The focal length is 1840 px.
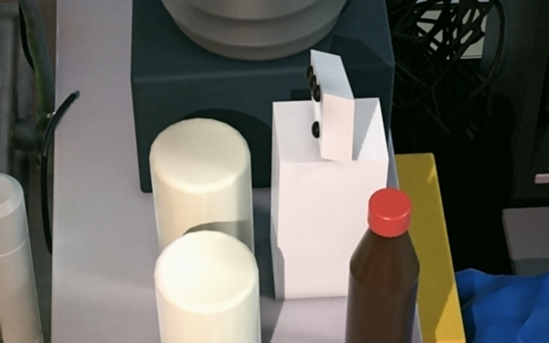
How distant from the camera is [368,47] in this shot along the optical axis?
5.653 feet

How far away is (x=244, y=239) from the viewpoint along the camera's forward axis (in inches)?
66.93

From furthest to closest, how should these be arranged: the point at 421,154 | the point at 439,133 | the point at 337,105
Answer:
1. the point at 439,133
2. the point at 421,154
3. the point at 337,105

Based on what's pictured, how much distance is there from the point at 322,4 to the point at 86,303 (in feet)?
1.171

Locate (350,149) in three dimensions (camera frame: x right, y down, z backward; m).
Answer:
(0.065, -0.019, -1.565)

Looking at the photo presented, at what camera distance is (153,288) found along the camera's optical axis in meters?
1.742

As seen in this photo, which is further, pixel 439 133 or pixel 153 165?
pixel 439 133

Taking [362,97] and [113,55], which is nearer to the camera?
[362,97]

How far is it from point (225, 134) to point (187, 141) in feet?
0.116

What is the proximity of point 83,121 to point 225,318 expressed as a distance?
401 mm

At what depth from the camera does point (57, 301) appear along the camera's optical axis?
1730mm

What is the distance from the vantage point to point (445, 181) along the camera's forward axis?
7.581ft

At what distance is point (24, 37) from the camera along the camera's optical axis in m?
2.217

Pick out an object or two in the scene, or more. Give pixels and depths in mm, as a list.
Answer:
- sauce bottle (383, 314): 1562 mm
- white angular block (347, 133): 1553 mm

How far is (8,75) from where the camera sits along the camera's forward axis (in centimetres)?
228.7

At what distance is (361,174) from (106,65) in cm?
43.3

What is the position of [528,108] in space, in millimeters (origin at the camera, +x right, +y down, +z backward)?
(281, -70, -2035)

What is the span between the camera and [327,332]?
67.26 inches
